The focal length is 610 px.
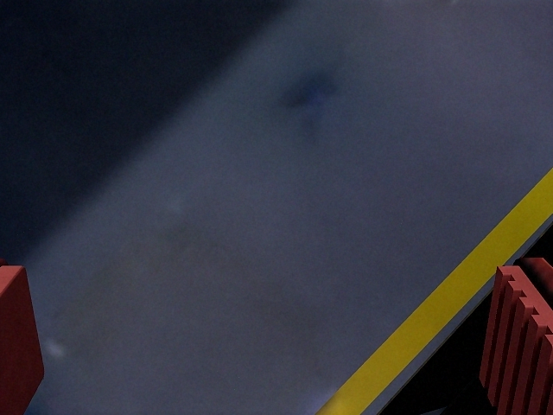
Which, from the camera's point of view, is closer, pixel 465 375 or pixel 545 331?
pixel 545 331

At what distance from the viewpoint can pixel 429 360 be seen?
75.7cm

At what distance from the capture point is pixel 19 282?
0.084 meters

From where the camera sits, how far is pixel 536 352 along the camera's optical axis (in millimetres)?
73

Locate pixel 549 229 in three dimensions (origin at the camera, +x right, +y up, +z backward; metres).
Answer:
(0.348, -0.028, -0.777)

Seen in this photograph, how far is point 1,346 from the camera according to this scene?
0.078 m

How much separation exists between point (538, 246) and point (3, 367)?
0.787 meters

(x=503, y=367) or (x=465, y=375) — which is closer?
(x=503, y=367)

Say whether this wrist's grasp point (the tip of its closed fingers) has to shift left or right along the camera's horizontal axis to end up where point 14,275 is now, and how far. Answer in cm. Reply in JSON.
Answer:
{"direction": "left", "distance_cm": 3.3}

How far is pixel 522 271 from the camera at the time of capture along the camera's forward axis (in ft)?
0.273

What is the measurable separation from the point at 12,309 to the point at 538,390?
67 millimetres

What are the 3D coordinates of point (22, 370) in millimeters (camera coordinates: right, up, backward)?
(-35, -23, -85)

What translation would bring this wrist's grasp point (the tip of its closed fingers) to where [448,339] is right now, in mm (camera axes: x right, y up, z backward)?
(216, -150, -664)

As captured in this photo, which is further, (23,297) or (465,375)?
(465,375)

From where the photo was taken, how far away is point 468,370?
0.756 m

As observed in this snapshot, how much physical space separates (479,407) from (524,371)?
56.4 centimetres

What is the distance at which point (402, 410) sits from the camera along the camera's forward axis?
750mm

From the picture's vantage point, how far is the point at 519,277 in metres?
0.082

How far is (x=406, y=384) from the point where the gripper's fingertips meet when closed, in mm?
709

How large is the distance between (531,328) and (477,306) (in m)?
0.736

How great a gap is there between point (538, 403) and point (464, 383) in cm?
73.8

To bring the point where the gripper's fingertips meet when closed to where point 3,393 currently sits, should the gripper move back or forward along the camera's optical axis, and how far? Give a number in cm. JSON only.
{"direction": "back", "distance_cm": 1.7}

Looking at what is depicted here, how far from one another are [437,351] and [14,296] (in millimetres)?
735

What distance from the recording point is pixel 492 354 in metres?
0.088

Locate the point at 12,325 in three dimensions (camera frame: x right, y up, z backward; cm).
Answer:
(-3.5, -1.6, -8.2)
